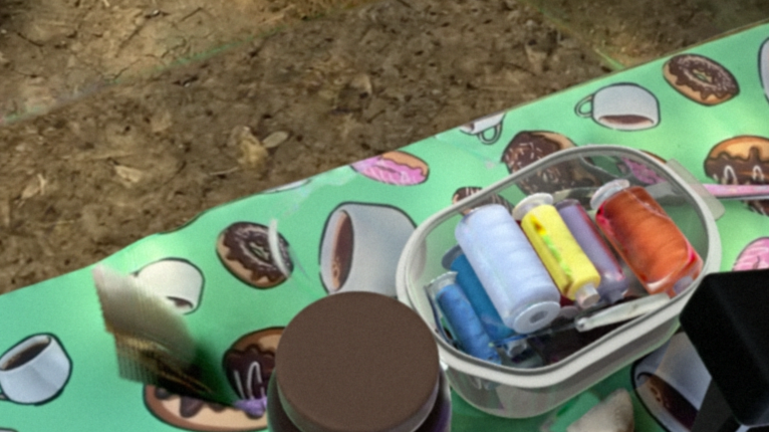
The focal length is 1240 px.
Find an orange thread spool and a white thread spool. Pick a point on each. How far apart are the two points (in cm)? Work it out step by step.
Orange thread spool: pixel (671, 261), depth ≈ 60.6 cm
White thread spool: pixel (499, 256), depth ≈ 60.4 cm
Difference across the image ≈ 8.4 cm
Depth difference = 60.6 - 60.4 = 0.2 cm
Distance = sqrt(difference across the image^2 + depth difference^2) = sqrt(8.4^2 + 0.2^2) = 8.4 cm
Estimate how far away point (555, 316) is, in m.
0.612
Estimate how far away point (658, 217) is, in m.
0.621
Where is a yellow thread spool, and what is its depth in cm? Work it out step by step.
Position in the image: (541, 232)
Opposite edges: (525, 197), (595, 303)
Size in pixels = sqrt((595 - 525)^2 + (303 - 197)^2) = 127 px
True size ≈ 6.5 cm
Depth = focal length * true size / size in pixels = 1240 * 6.5 / 127 = 63.5 cm
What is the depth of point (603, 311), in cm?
60.8
